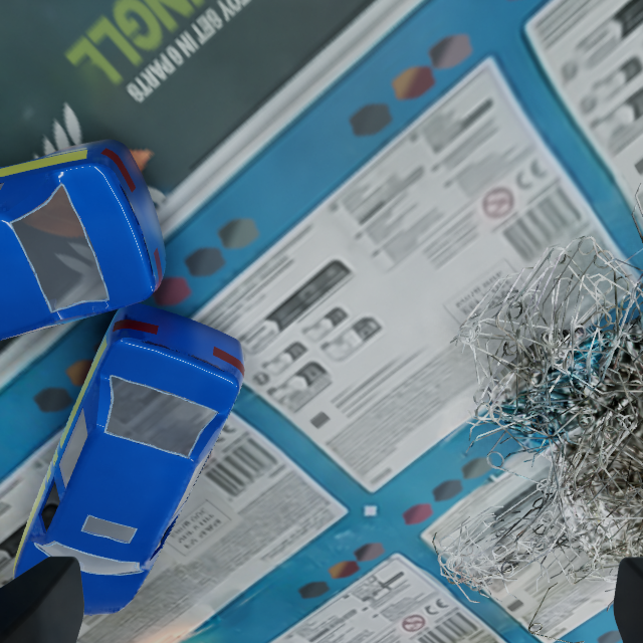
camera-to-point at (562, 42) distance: 8.4 inches
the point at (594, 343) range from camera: 10.3 inches
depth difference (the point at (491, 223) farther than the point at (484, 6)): 1.5 inches
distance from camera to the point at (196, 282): 9.1 inches
